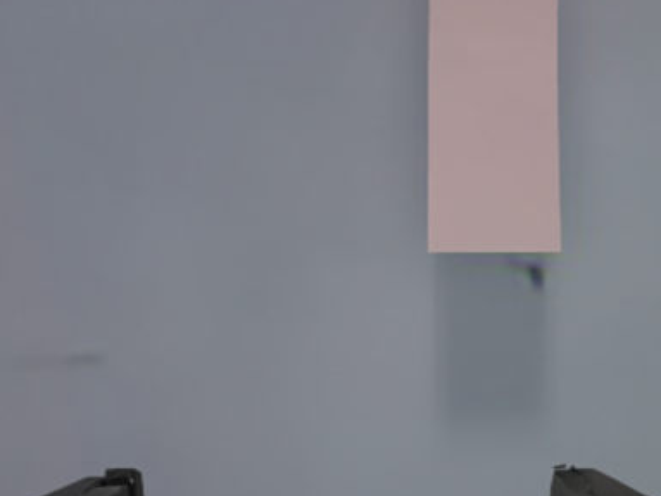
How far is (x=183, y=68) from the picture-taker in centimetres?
15.1

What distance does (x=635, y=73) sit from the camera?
140 mm

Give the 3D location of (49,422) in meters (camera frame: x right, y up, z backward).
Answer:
(-0.055, -0.034, -0.177)

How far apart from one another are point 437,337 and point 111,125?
68mm

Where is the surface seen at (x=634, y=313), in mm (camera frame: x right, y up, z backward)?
(54, -12, -152)

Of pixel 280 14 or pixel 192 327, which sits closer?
pixel 280 14

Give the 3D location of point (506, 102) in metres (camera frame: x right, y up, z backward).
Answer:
(0.027, 0.022, -0.132)

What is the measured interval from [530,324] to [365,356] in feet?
0.102

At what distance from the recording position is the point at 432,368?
0.161 m

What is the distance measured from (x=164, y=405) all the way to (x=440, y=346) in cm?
5.5

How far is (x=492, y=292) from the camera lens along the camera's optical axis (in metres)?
0.155

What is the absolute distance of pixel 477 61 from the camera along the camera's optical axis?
13.3 centimetres

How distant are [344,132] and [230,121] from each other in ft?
0.064

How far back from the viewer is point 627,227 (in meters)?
0.148

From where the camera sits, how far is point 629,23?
0.138 meters

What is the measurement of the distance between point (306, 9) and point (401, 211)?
37 mm

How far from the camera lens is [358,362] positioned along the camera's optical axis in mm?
163

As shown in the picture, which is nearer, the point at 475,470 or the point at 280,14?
the point at 280,14

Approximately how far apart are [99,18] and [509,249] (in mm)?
78

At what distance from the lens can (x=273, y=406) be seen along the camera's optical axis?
16.9 centimetres
